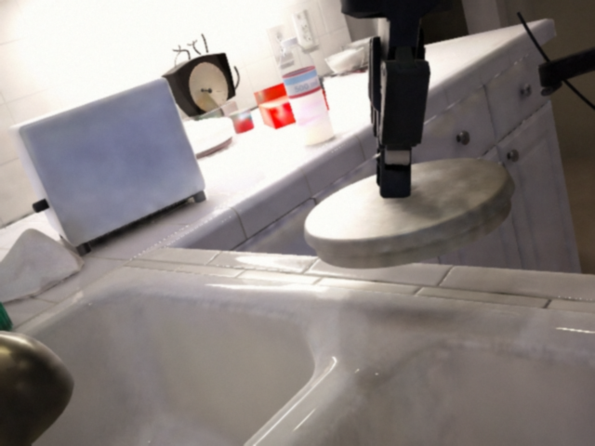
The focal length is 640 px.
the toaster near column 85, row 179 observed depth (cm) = 93.5
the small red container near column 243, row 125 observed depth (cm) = 152.3
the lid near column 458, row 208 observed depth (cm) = 41.9
